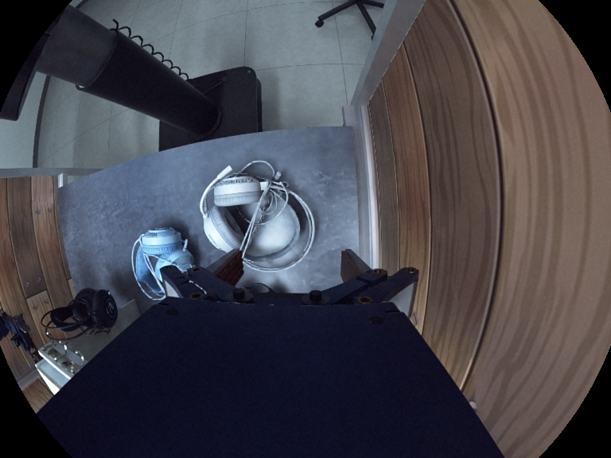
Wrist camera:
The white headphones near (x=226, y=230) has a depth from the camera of 402 mm.
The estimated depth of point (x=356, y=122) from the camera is 498 mm.
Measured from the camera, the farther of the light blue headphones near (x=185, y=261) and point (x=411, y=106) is the light blue headphones near (x=185, y=261).
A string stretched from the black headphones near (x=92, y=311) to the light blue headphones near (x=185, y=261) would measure 288 mm.
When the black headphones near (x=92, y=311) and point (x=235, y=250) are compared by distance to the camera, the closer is point (x=235, y=250).
